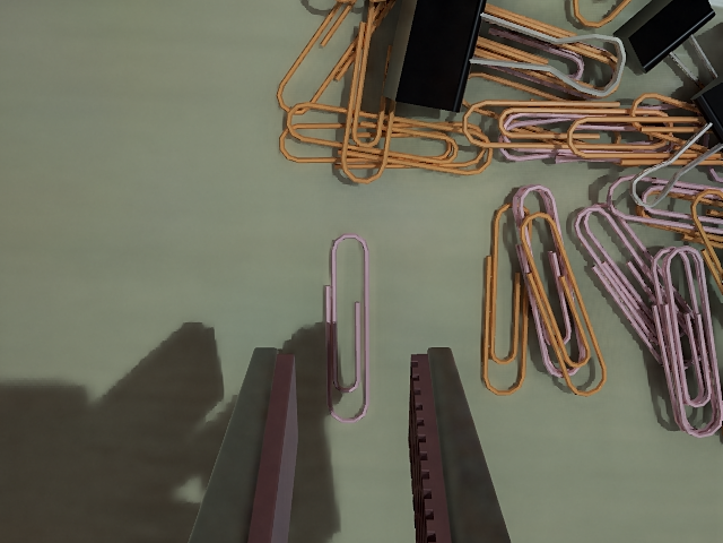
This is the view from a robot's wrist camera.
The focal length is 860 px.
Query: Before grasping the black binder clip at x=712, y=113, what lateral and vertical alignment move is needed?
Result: right: 0.08 m and up: 0.04 m
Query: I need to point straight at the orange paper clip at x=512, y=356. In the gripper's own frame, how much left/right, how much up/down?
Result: right: 0.04 m and down: 0.02 m
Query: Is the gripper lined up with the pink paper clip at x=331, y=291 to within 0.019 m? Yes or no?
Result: yes
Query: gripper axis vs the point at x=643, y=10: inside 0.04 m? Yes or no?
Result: no
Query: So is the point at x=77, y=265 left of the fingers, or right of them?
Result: left
